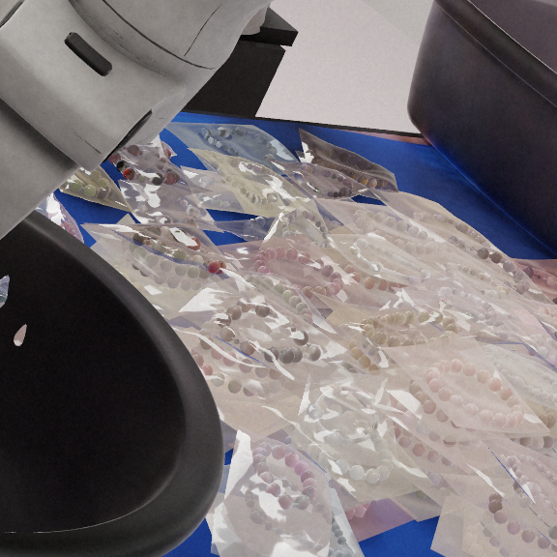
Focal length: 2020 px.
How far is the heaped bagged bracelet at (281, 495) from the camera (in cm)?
107.6
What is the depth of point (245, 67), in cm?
178.2
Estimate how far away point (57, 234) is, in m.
1.046
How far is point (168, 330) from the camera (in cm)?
100.7
